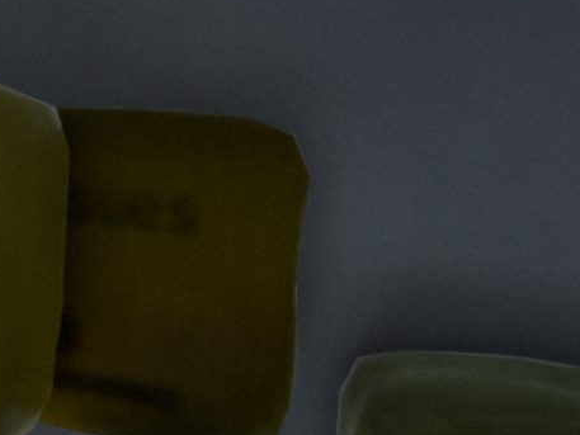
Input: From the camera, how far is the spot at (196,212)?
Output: Relative to the camera, the spot at (196,212) sits at a depth of 17.5 centimeters.
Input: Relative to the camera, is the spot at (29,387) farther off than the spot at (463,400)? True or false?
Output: False
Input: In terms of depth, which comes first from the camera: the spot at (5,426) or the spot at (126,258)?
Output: Of the spot at (5,426) and the spot at (126,258), the one in front from the camera's view is the spot at (5,426).
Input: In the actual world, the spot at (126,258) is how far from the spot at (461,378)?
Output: The estimated distance from the spot at (461,378) to the spot at (126,258) is 10.5 centimeters.
